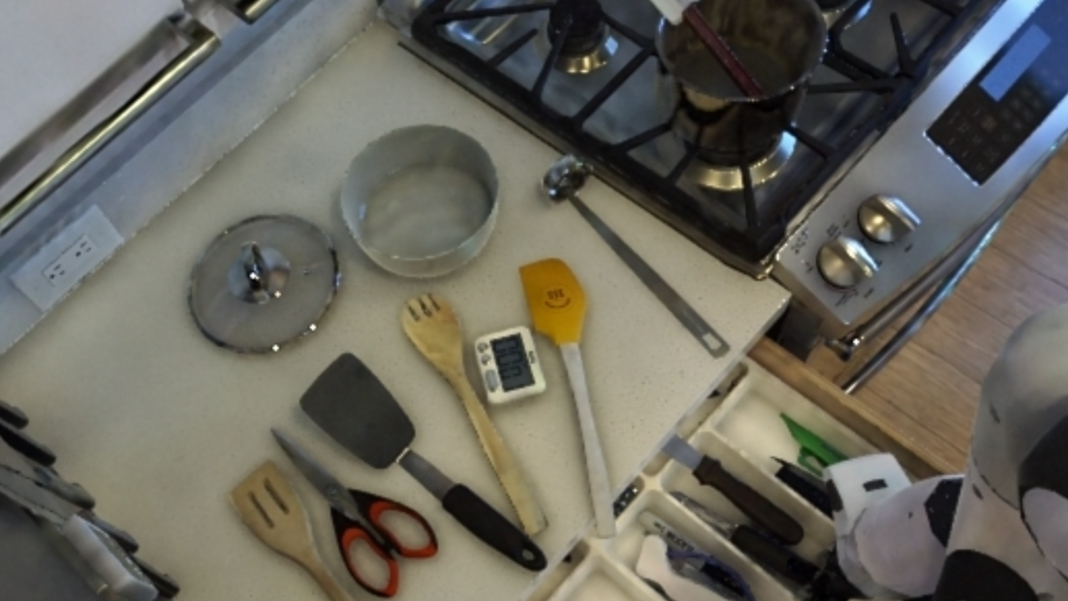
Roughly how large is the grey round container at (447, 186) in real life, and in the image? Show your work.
Actual size ~ 17.8 cm
Opposite edges: (341, 201), (497, 201)
Size in pixels = 497 - 341 = 156 px
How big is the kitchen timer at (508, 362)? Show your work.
Actual size ~ 7.9 cm
Opposite edges: (500, 331), (518, 400)
Size in pixels = sqrt((518 - 500)**2 + (400 - 331)**2) = 71 px
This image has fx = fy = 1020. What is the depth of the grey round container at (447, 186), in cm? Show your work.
Depth = focal length * actual size / size in pixels = 1020 * 17.8 / 156 = 116.4 cm
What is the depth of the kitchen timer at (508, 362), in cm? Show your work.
Depth = focal length * actual size / size in pixels = 1020 * 7.9 / 71 = 113.5 cm
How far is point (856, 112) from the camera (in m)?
1.188
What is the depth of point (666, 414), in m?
1.042
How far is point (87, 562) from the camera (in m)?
0.763
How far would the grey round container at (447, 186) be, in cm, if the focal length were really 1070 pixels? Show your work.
Depth = focal length * actual size / size in pixels = 1070 * 17.8 / 156 = 122.1 cm
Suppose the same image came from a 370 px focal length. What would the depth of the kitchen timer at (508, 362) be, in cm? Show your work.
Depth = focal length * actual size / size in pixels = 370 * 7.9 / 71 = 41.2 cm
